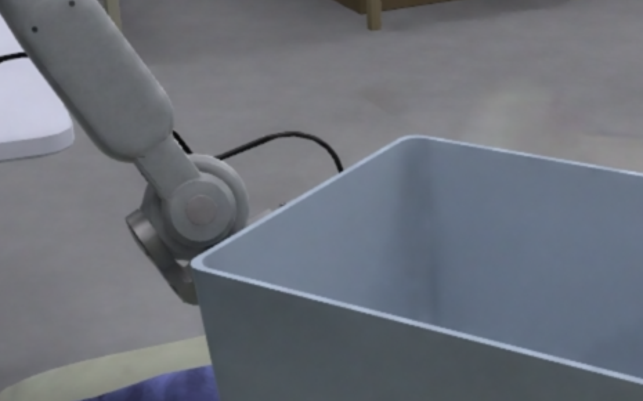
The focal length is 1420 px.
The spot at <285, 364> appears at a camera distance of 1.03 m.
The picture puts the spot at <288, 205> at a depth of 1.15 m.
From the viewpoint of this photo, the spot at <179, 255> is 1.23 m away.
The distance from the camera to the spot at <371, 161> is 1.23 m.
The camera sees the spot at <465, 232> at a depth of 1.28 m.
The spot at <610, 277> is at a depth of 1.21 m.
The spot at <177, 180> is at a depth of 1.21 m.
